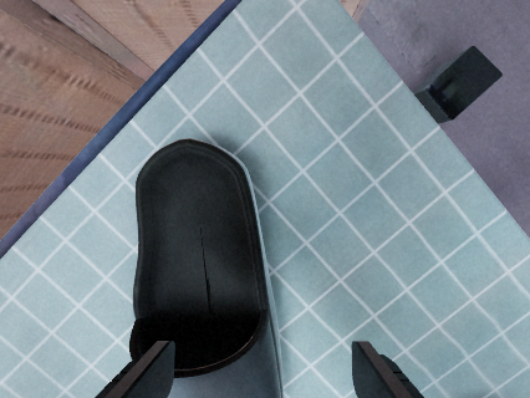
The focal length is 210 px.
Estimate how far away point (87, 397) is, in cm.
20.6
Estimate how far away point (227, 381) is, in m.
0.13
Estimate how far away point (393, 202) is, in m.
0.18
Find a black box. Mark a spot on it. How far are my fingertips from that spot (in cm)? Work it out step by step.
Where the fingertips would meet: at (263, 355), depth ~ 10.2 cm
Black box: at (452, 85), depth ~ 73.4 cm
Ahead = object depth - fingertip depth = 73.4 - 10.2 = 63.2 cm
Right of the fingertips ~ 62.7 cm
Down from the fingertips ~ -47.0 cm
Distance = sqrt(ahead**2 + right**2 + down**2) = sqrt(63.2**2 + 62.7**2 + (-47.0)**2) = 100.7 cm
